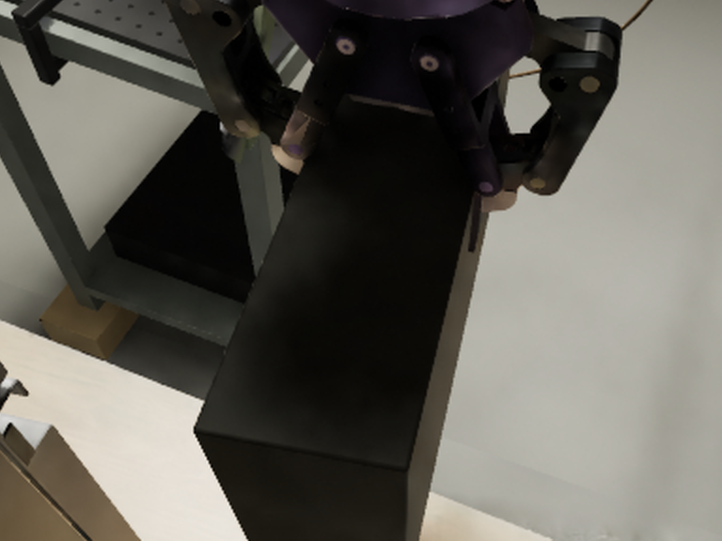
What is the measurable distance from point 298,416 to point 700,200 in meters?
1.956

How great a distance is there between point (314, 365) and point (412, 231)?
2.36 inches

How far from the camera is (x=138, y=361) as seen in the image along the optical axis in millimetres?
1668

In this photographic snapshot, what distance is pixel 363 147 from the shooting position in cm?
29.6

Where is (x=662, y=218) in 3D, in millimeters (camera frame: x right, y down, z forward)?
(761, -134, 1915)

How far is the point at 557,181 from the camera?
0.882ft

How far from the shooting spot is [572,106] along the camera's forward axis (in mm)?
242

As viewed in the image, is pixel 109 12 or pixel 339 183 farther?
pixel 109 12

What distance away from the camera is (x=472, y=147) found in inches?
10.34

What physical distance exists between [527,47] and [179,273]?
137.5 cm

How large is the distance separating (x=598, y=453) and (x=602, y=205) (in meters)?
0.676

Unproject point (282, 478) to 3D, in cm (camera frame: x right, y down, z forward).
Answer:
(-2.3, 6.3, 24.5)

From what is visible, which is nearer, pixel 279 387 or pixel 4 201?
pixel 279 387

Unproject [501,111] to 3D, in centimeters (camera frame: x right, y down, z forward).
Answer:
(5.0, -5.7, 28.2)

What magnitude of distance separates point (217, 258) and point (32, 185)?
1.018 feet

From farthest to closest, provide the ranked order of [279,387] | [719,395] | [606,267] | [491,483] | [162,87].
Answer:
[606,267], [719,395], [491,483], [162,87], [279,387]

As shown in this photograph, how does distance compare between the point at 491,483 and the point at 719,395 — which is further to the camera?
the point at 719,395

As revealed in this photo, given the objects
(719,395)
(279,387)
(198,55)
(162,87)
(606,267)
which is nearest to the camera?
(279,387)

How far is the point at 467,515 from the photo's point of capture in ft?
1.939

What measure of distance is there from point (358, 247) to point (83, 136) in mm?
1883

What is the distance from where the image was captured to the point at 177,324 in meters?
1.535

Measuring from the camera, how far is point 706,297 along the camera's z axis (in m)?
1.777

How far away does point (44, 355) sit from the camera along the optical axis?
2.196 feet
